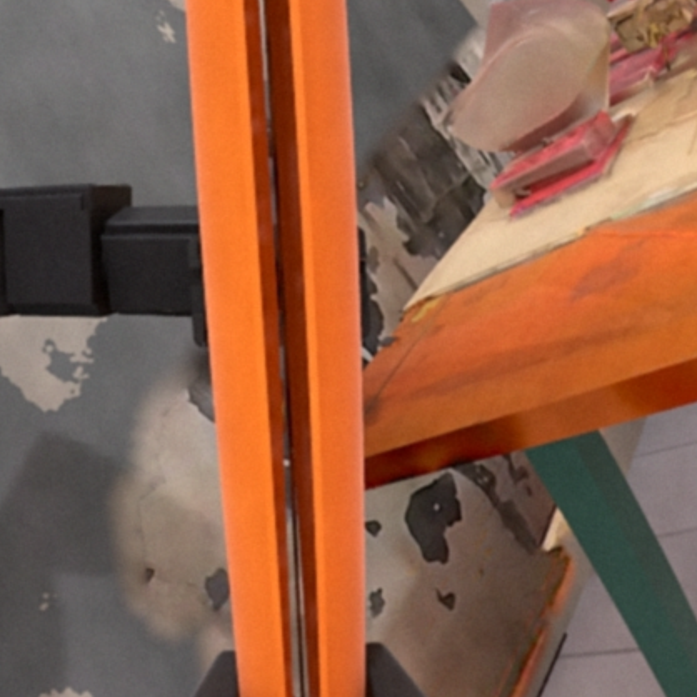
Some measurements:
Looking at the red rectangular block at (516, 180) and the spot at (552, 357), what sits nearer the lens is the spot at (552, 357).
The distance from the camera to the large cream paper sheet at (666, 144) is 64.5 centimetres.
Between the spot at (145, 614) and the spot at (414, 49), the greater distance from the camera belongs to the spot at (414, 49).
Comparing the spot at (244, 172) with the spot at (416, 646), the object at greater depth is the spot at (416, 646).
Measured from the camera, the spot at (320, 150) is 6.6 centimetres away.
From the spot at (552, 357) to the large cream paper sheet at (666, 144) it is 31.9 centimetres.
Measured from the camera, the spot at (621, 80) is 95.6 centimetres away.
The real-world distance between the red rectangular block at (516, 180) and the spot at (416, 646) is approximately 75.0 centimetres.
